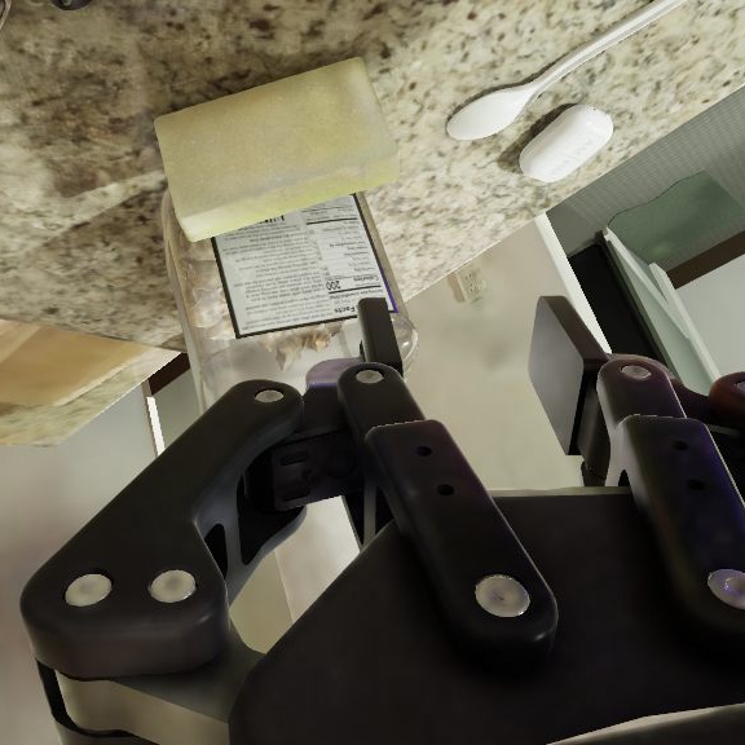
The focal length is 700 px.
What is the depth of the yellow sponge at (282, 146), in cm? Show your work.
Real size ≈ 11.4 cm
Endpoints: (168, 181), (385, 115)
Apparent size = √((385 - 168)² + (181 - 115)²) = 227 px
Distance = focal length · real size / apparent size = 700 · 11.4 / 227 = 35.2 cm
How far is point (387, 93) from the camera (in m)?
0.402
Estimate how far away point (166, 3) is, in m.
0.312
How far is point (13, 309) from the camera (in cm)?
49.0
